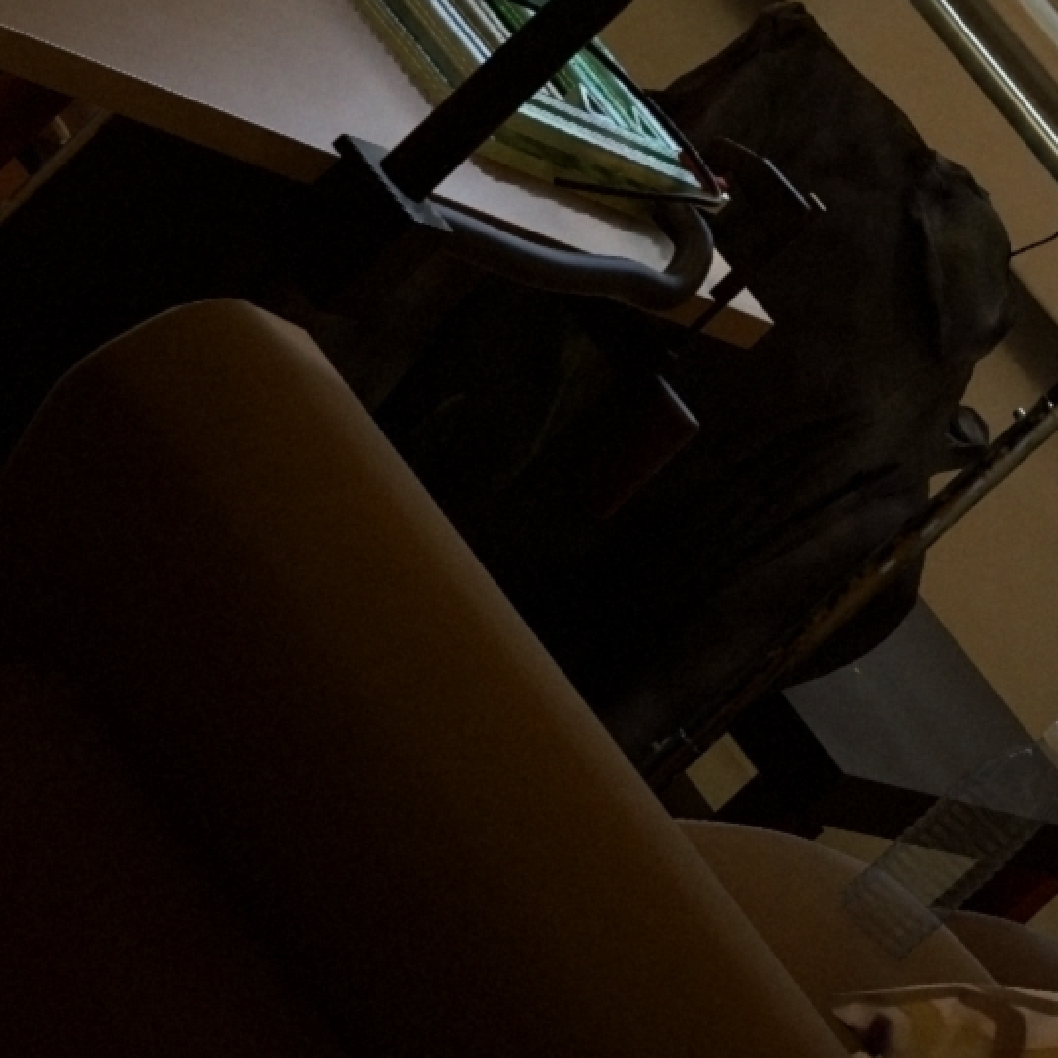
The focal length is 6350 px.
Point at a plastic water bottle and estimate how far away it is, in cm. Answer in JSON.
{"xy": [980, 810], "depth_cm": 411.7}
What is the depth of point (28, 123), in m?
4.930
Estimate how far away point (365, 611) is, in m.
3.040
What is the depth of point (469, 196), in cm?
373.1
